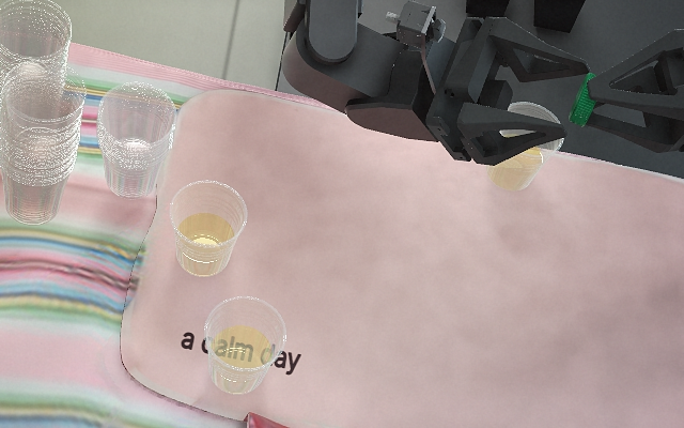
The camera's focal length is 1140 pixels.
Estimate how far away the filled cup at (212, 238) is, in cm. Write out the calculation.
Physical size ≈ 8.6 cm
Opposite edges: (201, 181), (219, 272)
Apparent size = √((219 - 201)² + (272 - 181)²) = 93 px
Depth = focal length · physical size / apparent size = 1140 · 8.6 / 93 = 105.4 cm
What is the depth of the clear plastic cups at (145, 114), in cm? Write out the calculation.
Physical size ≈ 6.7 cm
Opposite edges: (97, 114), (176, 114)
Apparent size = 176 - 97 = 79 px
Depth = focal length · physical size / apparent size = 1140 · 6.7 / 79 = 96.7 cm
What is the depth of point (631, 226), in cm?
113.6
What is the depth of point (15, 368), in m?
0.944
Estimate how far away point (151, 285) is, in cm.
101.0
